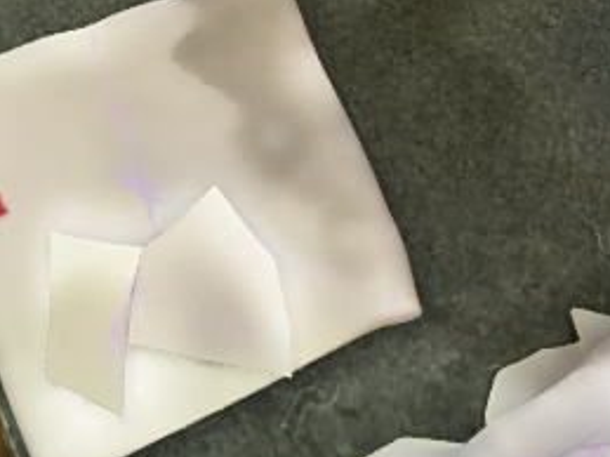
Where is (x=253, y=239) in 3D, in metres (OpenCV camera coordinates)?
(-0.028, 0.005, 0.649)

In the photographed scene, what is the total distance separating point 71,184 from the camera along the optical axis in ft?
2.253

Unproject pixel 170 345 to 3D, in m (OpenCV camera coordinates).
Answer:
(-0.069, 0.060, 0.637)

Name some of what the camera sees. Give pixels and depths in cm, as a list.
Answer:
- folded shirt (133, 142): 69.0 cm

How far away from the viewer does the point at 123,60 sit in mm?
708

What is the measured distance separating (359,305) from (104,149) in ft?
0.583

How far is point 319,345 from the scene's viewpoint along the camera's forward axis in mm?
627

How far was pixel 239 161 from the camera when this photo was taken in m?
0.674

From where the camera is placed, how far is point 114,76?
2.314 feet

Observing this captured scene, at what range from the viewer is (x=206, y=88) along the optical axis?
2.272 feet

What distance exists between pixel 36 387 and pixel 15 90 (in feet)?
0.594

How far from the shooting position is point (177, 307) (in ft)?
2.112

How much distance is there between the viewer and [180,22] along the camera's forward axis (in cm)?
71.2
